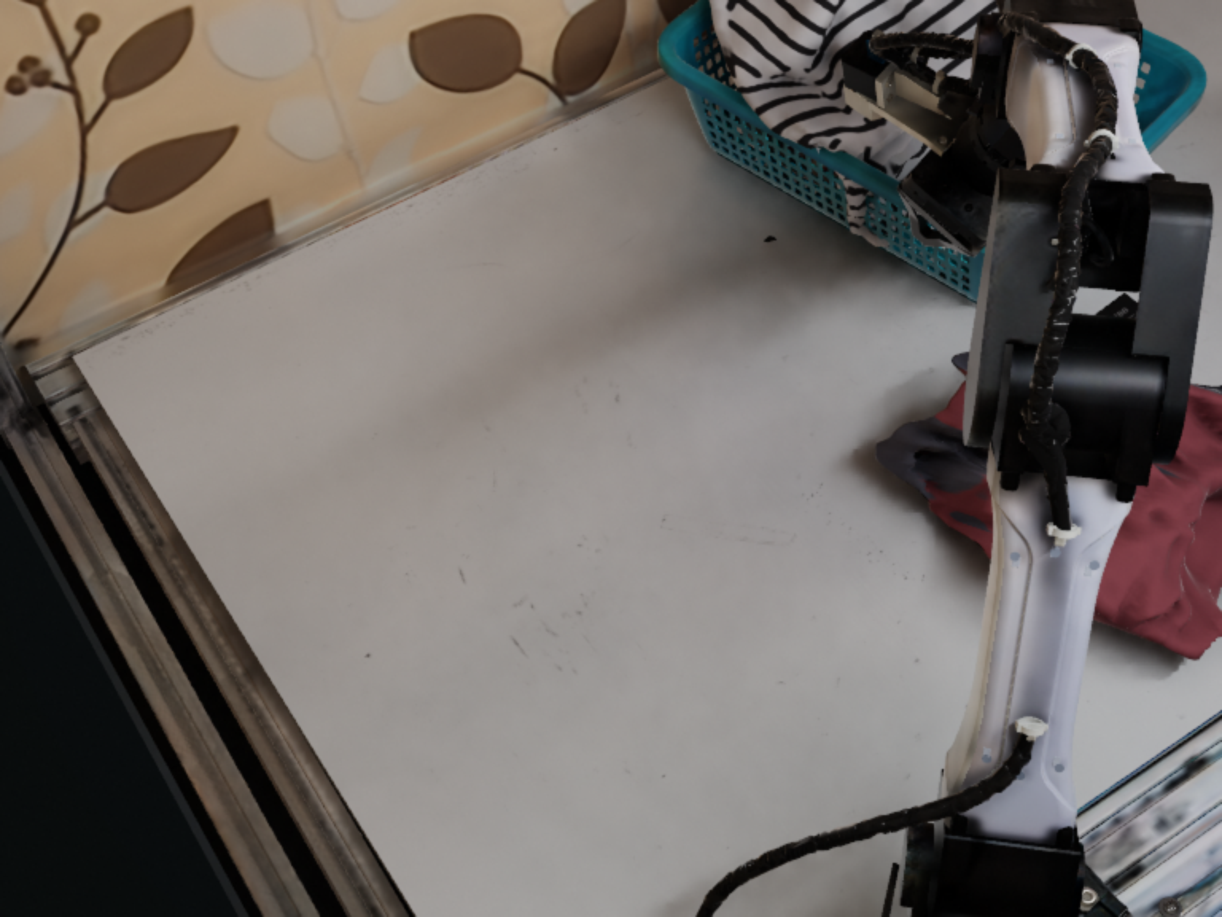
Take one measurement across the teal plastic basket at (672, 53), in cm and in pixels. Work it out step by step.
Physical span ≈ 30.0 cm
Edges: (662, 31), (957, 292)
Apparent span = √((957 − 662)² + (292 − 31)²) = 394 px
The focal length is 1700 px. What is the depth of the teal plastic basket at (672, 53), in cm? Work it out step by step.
Distance from the camera = focal length × physical span / apparent span = 1700 × 30.0 / 394 = 129.4 cm
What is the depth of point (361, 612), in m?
1.124
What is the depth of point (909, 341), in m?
1.250
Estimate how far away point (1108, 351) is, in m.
0.742
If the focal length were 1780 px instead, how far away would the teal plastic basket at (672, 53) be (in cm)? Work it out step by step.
Distance from the camera = focal length × physical span / apparent span = 1780 × 30.0 / 394 = 135.5 cm
